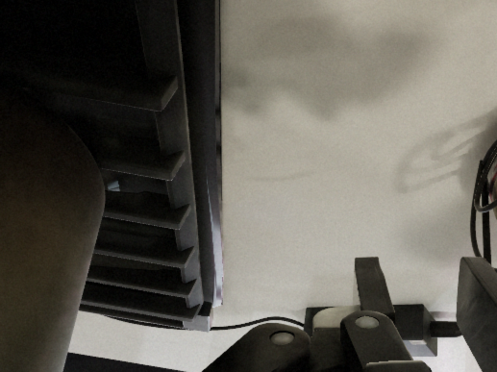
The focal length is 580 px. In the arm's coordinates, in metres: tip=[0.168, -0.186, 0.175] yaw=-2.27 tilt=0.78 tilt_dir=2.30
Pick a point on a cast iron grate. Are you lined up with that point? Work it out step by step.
Cast iron grate: at (175, 209)
Where the gripper would land if it went straight down: (425, 27)
Error right in the picture ≈ -0.119 m
Error up in the picture ≈ -0.134 m
Picture right, in the arm's axes = (cos(yaw), sin(yaw)) = (cos(-2.27), sin(-2.27)) = (-0.644, -0.765)
Picture up, in the arm's axes = (-sin(yaw), cos(yaw)) = (0.765, -0.644)
Move = error right × picture right + error up × picture up = -0.119 × (-0.644, -0.765) + (-0.134) × (0.765, -0.644) = (-0.026, 0.177) m
New position = tip + move = (0.168, -0.186) + (-0.026, 0.177) = (0.142, -0.009) m
Length of the move = √((-0.026)² + 0.177²) = 0.179 m
Lined up (within 0.02 m)? 0.179 ≥ 0.02, so no
